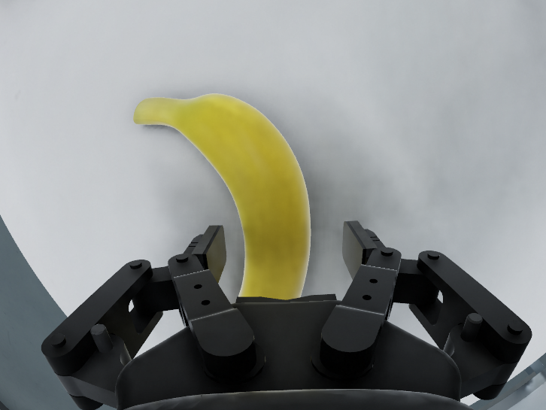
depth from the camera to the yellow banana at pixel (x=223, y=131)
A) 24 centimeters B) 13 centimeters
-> B) 13 centimeters
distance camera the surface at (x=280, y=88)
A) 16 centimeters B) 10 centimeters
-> A) 16 centimeters
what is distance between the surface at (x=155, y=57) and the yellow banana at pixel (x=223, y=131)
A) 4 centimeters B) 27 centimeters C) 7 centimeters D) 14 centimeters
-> C) 7 centimeters
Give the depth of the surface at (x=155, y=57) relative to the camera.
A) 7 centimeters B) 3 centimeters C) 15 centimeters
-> C) 15 centimeters
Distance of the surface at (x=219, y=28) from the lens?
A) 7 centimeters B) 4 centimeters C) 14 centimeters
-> C) 14 centimeters
